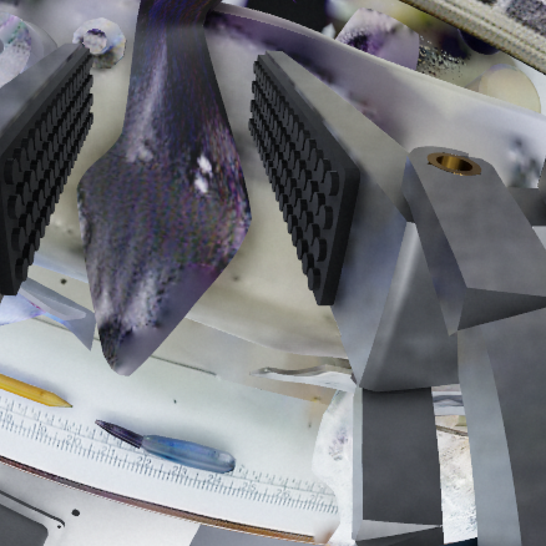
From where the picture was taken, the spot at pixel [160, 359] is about 36.4 cm away.
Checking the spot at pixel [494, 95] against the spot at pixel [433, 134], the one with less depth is the spot at pixel [433, 134].
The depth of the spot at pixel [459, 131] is 15.3 cm.
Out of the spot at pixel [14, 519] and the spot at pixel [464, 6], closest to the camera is the spot at pixel [464, 6].
